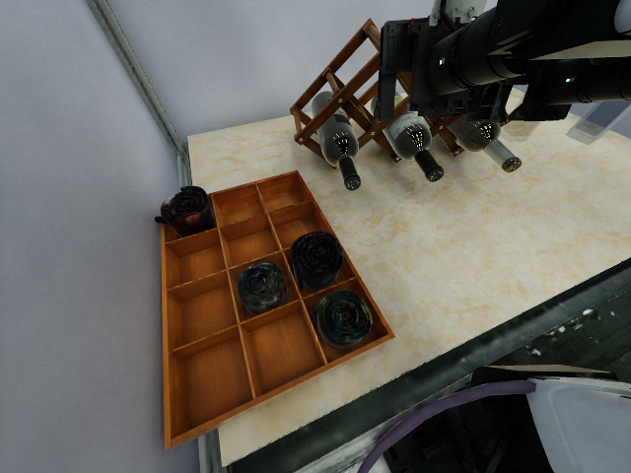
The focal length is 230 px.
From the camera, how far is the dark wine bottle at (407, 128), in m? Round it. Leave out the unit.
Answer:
0.45
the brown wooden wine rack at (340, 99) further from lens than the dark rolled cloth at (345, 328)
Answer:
yes
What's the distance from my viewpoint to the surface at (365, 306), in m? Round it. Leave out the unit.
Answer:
0.29
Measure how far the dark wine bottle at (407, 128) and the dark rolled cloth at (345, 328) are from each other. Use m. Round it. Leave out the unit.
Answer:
0.40
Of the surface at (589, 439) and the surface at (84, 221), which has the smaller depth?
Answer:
surface at (589, 439)
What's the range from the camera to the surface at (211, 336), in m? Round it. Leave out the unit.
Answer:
0.28
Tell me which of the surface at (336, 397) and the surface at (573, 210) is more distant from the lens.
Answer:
surface at (573, 210)
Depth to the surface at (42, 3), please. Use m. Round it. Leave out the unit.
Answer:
0.28
